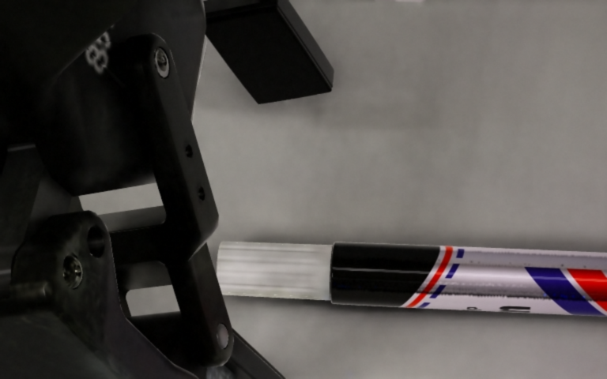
Distance from camera to point column 39, row 210: does it exceed 53 cm?
Options: Yes | No
Answer: No
Which sits in front relative to the camera, point column 37, row 98 or point column 454, row 29?
Options: point column 454, row 29 | point column 37, row 98
Answer: point column 37, row 98
I'd like to know how much farther point column 296, row 335 is than point column 104, row 128 from where the camera is.
Options: 9.3 cm | 15.9 cm
Answer: 9.3 cm
How far is point column 375, row 59 from where the picture was taken?
Options: 23.3 cm | 42.2 cm
Answer: 42.2 cm
